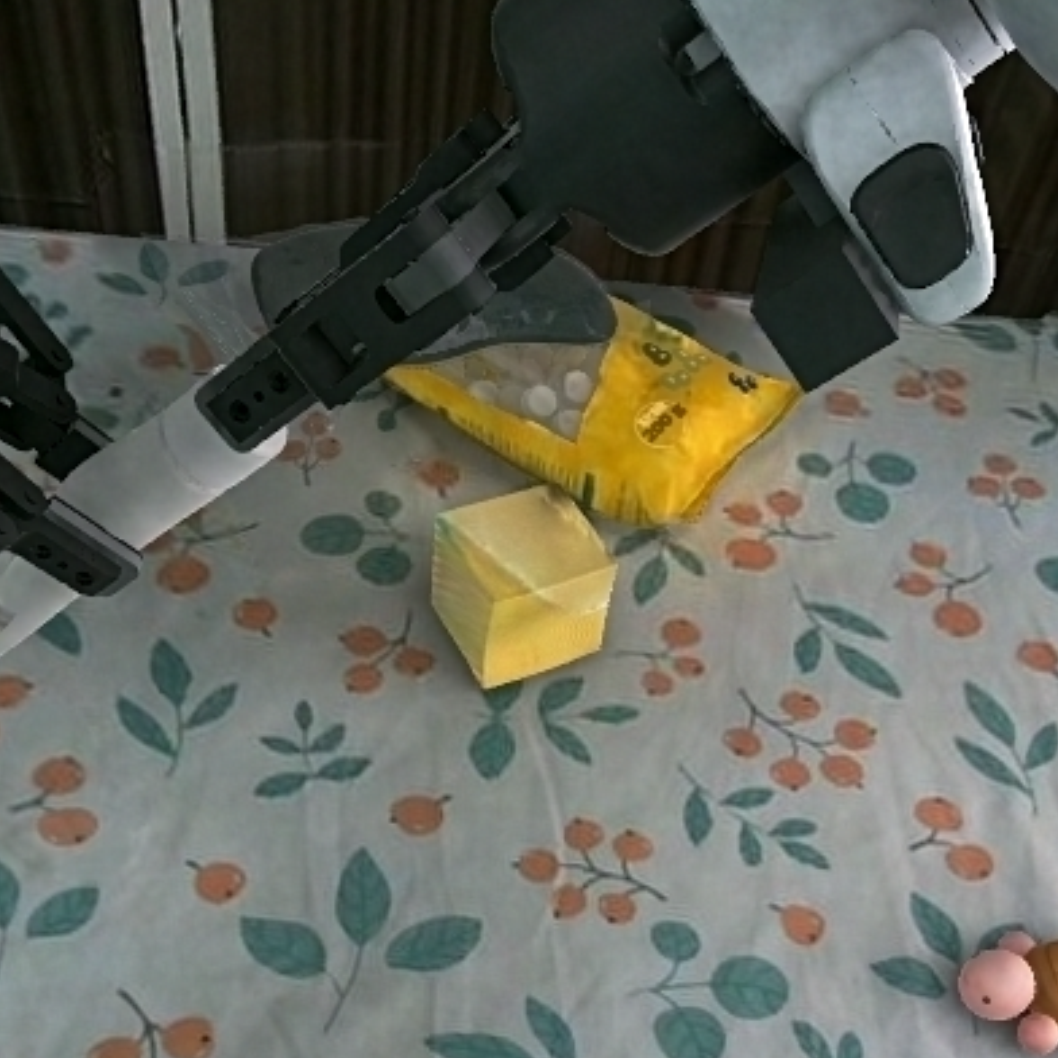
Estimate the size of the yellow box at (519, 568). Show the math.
Real size ≈ 9.4 cm
Opposite edges: (498, 497), (550, 669)
Size in the image = √((550 - 498)² + (669 - 497)²) = 180 px
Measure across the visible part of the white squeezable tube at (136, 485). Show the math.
Real size ≈ 3.2 cm
Opposite edges: (109, 445), (167, 530)
Size in the image = √((167 - 109)² + (530 - 445)²) = 103 px
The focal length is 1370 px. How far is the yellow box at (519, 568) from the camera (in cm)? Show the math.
Depth = focal length × real size / size in the image = 1370 × 9.4 / 180 = 71.5 cm
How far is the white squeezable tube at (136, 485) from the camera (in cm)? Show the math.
Depth = focal length × real size / size in the image = 1370 × 3.2 / 103 = 42.6 cm
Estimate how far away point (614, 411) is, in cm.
79.4
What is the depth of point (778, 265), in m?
0.340
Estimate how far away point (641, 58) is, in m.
0.307
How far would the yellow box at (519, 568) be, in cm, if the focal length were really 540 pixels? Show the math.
Depth = focal length × real size / size in the image = 540 × 9.4 / 180 = 28.2 cm
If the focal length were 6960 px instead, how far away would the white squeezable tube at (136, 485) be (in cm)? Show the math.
Depth = focal length × real size / size in the image = 6960 × 3.2 / 103 = 216.2 cm
